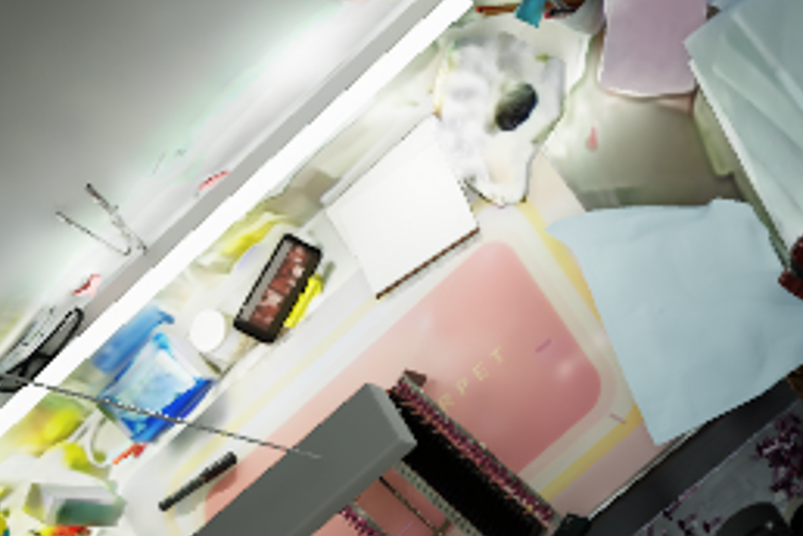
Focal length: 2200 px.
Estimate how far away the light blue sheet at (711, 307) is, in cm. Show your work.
Actual size ≈ 27.3 cm
Opposite edges: (660, 206), (756, 395)
Size in the image = √((756 − 660)² + (395 − 206)²) = 212 px
Distance from the camera = focal length × actual size / size in the image = 2200 × 27.3 / 212 = 283.3 cm
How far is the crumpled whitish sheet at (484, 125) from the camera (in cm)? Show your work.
Actual size ≈ 20.7 cm
Opposite edges: (460, 181), (523, 40)
Size in the image = √((523 − 460)² + (181 − 40)²) = 154 px
Distance from the camera = focal length × actual size / size in the image = 2200 × 20.7 / 154 = 295.7 cm
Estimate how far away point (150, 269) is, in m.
2.923
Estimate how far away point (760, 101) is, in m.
2.700
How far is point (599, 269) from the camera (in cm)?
281.6
